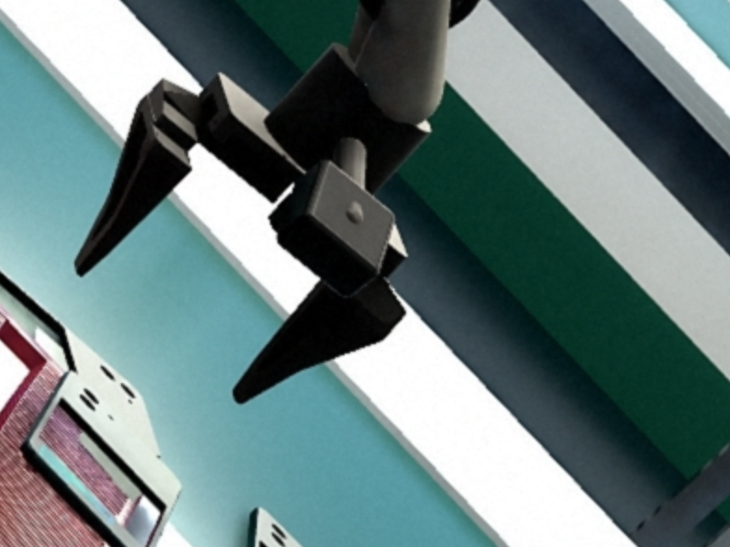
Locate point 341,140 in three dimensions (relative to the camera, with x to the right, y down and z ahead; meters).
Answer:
(-0.010, -0.056, 2.369)

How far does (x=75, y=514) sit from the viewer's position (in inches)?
92.96

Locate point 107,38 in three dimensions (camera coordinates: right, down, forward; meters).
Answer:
(-0.151, -0.138, 3.260)

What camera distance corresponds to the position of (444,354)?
3361mm

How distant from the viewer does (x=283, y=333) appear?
95.95 inches

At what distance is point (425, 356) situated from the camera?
3311 mm

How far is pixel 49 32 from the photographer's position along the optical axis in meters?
3.141

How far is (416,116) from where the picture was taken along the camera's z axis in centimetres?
237.1

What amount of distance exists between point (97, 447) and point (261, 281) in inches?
25.11

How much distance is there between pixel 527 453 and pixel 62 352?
752 mm

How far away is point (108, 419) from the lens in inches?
98.44

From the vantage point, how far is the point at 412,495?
3.022 m

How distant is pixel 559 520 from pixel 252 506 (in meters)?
0.577

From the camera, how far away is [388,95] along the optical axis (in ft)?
7.755

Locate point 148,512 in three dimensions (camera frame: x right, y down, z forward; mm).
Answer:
(-98, 108, 2526)

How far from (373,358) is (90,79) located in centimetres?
22.9
